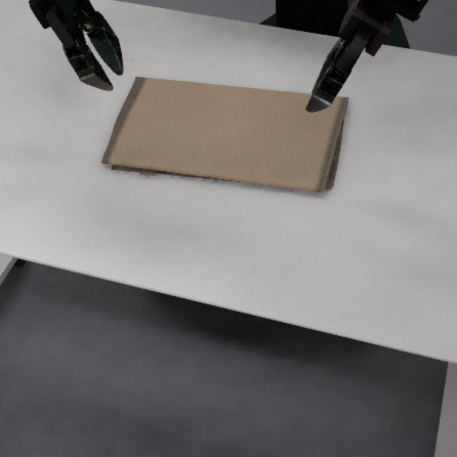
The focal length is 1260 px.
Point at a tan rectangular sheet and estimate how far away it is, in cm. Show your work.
Position in the image: (166, 111)
Edge pixels: (114, 123), (341, 145)
Size in the image = sqrt((341 - 114)^2 + (145 - 123)^2) = 228 px
Physical size ≈ 34.6 cm
Depth = focal length * physical size / size in the image = 1260 * 34.6 / 228 = 191.2 cm
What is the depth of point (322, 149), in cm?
186.2
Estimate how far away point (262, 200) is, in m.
1.819
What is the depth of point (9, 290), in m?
2.793
